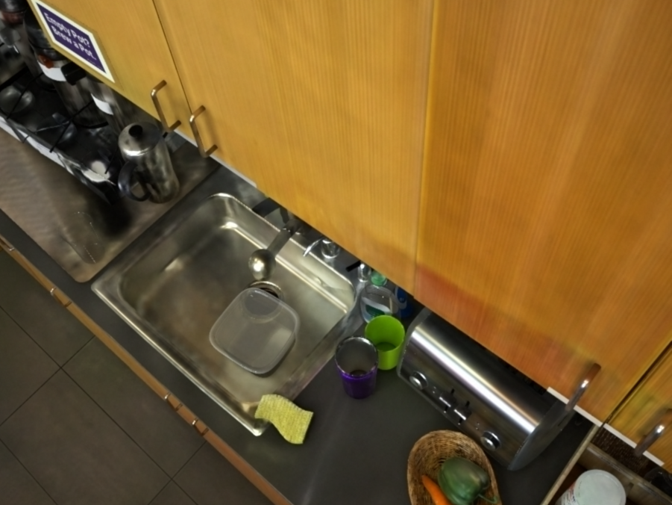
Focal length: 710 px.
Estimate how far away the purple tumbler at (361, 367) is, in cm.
134.9
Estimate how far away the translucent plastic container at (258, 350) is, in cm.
166.3
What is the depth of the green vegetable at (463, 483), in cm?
129.9
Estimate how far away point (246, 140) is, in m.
1.091
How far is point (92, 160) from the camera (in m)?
1.789
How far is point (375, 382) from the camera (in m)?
1.459
